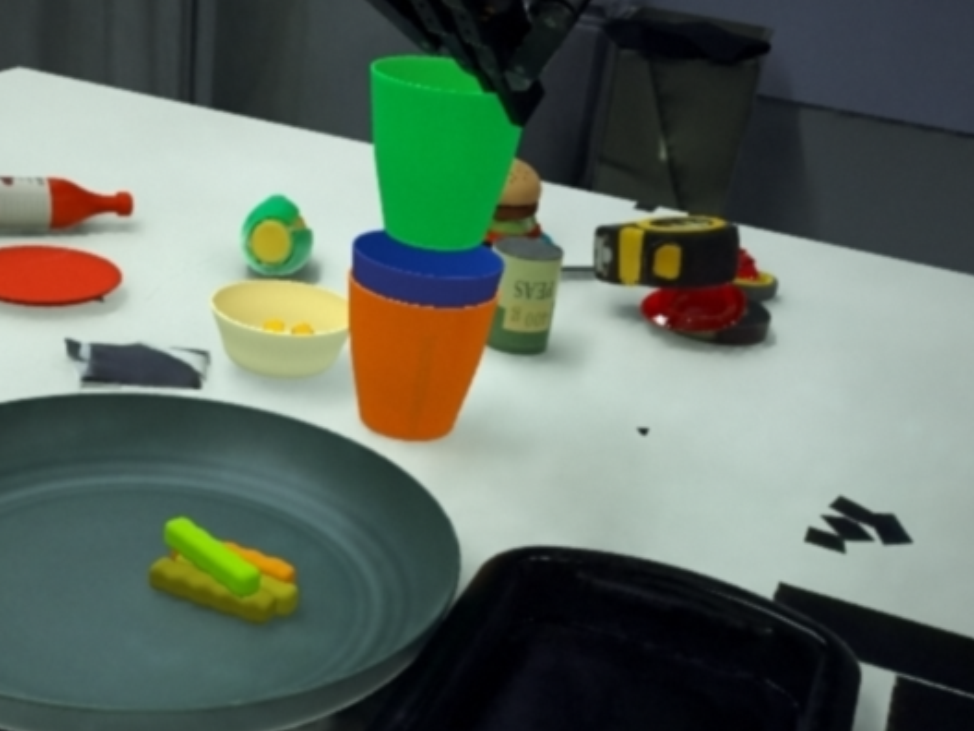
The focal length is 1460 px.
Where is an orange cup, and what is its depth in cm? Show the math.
Location: (403, 344)
Endpoints: (350, 349), (477, 368)
Span in pixels = √((477 - 350)² + (368 - 349)²) = 128 px
Actual span ≈ 6.6 cm
Depth = focal length · actual span / span in pixels = 1460 · 6.6 / 128 = 75.3 cm
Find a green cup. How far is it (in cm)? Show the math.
Location: (419, 128)
Endpoints: (374, 154), (514, 154)
Span in pixels = 514 - 374 = 140 px
Actual span ≈ 6.7 cm
Depth = focal length · actual span / span in pixels = 1460 · 6.7 / 140 = 69.9 cm
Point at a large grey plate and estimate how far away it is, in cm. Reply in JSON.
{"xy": [2, 514], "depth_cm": 62.3}
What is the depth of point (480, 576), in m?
0.583
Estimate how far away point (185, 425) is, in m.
0.680
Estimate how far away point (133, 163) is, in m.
1.146
